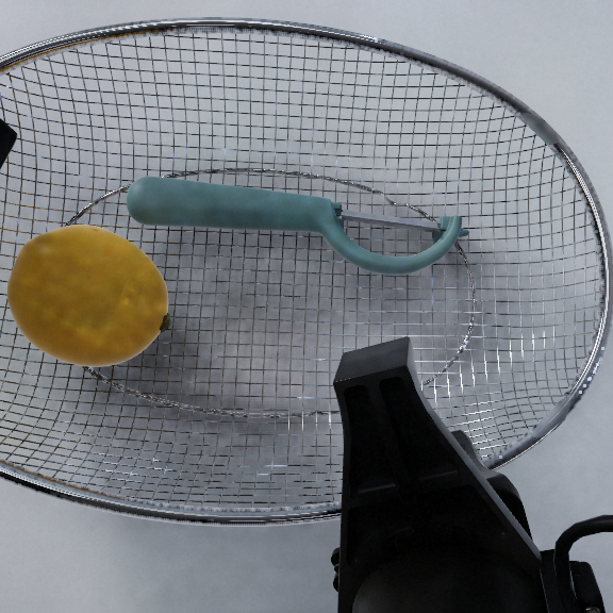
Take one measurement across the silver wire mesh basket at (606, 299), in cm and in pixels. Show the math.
Actual size: about 21.8 cm
Edge pixels: (286, 21), (286, 525)
Apparent size = 525 - 21 = 504 px
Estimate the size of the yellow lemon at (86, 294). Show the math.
Actual size: about 6.0 cm
Edge pixels: (64, 226), (110, 365)
Apparent size = sqrt((110 - 64)^2 + (365 - 226)^2) = 146 px
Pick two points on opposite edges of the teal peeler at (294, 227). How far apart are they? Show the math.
Actual size: about 15.5 cm
Edge pixels: (126, 204), (450, 249)
Apparent size = sqrt((450 - 126)^2 + (249 - 204)^2) = 327 px
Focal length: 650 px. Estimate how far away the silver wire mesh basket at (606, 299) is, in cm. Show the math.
Distance = focal length * actual size / apparent size = 650 * 21.8 / 504 = 28.1 cm
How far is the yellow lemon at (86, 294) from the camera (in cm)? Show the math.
Distance = focal length * actual size / apparent size = 650 * 6.0 / 146 = 26.7 cm
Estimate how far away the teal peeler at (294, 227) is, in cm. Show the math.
Distance = focal length * actual size / apparent size = 650 * 15.5 / 327 = 30.8 cm
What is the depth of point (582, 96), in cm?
38.4
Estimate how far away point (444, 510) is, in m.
0.181
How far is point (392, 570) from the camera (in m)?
0.177
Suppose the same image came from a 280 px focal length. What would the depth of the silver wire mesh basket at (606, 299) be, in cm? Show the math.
Distance = focal length * actual size / apparent size = 280 * 21.8 / 504 = 12.1 cm
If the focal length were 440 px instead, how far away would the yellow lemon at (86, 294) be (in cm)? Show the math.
Distance = focal length * actual size / apparent size = 440 * 6.0 / 146 = 18.1 cm
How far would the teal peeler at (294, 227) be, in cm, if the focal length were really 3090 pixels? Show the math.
Distance = focal length * actual size / apparent size = 3090 * 15.5 / 327 = 146.5 cm
